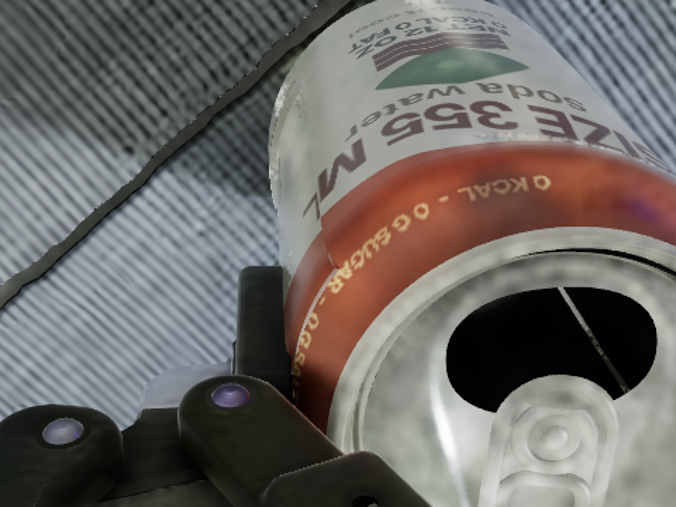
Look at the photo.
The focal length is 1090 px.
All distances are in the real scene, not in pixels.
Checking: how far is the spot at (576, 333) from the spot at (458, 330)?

2.6 cm

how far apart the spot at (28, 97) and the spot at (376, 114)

12.2 cm

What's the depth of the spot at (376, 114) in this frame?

15.8 cm

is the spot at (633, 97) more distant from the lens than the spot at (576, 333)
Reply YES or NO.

YES

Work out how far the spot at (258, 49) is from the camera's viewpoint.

25.1 cm

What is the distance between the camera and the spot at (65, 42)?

24.7 cm

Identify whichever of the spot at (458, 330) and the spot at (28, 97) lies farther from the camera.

the spot at (28, 97)

